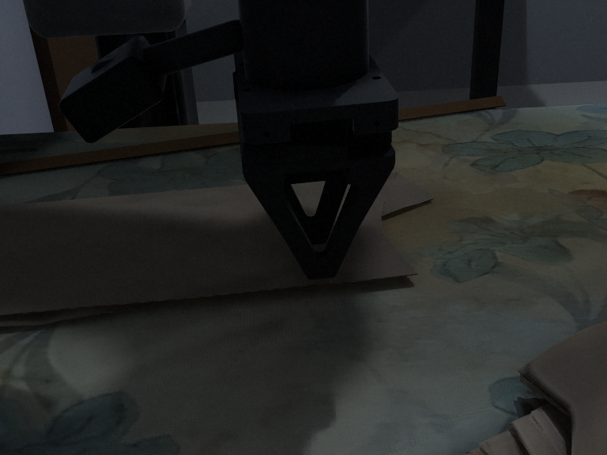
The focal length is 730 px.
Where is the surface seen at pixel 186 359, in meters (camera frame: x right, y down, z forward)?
(-0.055, 0.062, 0.341)

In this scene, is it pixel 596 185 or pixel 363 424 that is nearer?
pixel 363 424

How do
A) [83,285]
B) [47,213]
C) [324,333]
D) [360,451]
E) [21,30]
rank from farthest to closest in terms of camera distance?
[21,30]
[47,213]
[83,285]
[324,333]
[360,451]

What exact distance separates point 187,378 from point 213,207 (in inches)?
6.57

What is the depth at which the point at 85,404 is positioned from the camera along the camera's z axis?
12.46 inches

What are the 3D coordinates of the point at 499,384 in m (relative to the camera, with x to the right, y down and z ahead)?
(0.085, 0.068, 0.315)

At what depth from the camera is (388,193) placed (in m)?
0.479

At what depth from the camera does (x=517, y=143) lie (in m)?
0.552

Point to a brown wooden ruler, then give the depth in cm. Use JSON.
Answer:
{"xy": [232, 137], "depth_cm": 58.7}

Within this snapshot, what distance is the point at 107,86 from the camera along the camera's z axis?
31.0 cm

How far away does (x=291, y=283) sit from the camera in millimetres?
385

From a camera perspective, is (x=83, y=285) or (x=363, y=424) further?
(x=83, y=285)

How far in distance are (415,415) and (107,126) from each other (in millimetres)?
180

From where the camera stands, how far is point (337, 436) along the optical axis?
292mm

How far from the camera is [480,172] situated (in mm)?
509

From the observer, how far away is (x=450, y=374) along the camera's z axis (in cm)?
32.2

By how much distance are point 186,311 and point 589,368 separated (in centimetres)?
19.7

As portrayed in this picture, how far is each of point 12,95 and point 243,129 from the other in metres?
1.401
